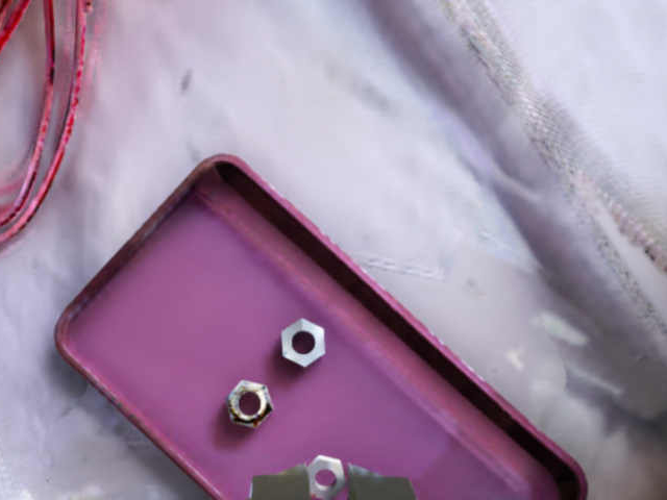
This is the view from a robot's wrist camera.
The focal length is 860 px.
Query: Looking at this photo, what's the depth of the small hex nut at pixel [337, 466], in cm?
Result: About 22.4 centimeters
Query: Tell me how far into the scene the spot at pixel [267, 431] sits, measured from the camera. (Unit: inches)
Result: About 10.5 inches
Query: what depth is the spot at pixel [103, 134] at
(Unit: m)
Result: About 0.284 meters
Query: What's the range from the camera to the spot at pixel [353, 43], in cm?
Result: About 29.0 centimeters
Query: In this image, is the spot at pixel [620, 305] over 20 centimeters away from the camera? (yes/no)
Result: Yes
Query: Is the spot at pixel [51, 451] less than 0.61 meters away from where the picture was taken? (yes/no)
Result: Yes
